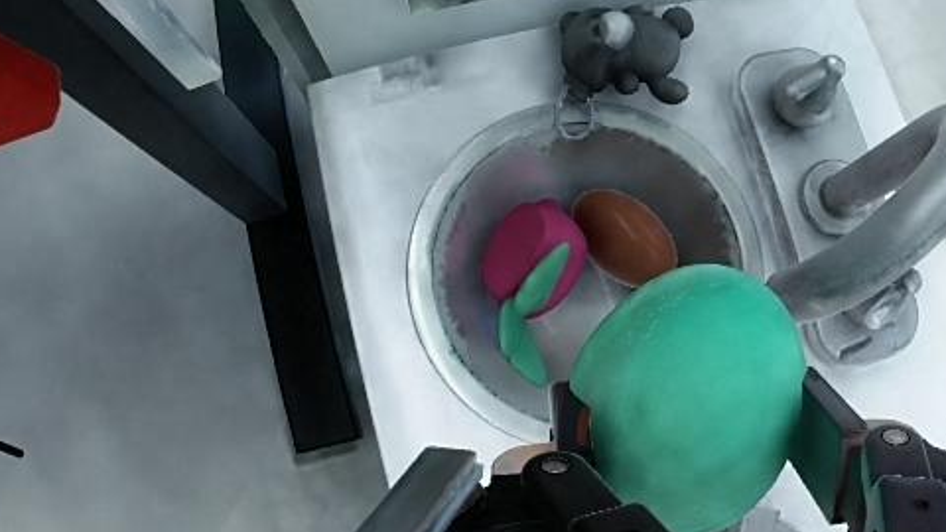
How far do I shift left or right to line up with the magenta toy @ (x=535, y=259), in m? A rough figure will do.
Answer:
It's 0.04 m left.
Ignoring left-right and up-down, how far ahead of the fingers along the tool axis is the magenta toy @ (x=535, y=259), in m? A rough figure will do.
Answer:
0.16 m in the pointing direction.
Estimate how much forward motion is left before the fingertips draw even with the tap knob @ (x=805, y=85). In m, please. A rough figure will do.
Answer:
0.14 m more.
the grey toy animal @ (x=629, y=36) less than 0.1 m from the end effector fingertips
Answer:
No.
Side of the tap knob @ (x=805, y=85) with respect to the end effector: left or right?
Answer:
Right!
